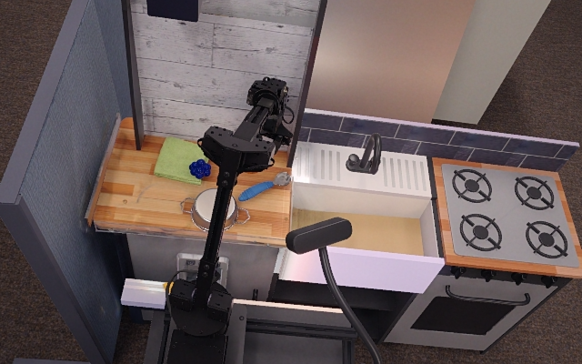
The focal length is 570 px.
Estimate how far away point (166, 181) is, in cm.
120.0
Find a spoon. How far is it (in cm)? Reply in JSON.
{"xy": [249, 193], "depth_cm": 119.2}
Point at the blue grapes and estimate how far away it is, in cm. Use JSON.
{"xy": [195, 167], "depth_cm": 118.9}
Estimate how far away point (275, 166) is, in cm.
126.4
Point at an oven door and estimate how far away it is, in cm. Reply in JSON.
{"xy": [451, 315], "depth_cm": 143.5}
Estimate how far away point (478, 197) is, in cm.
128.6
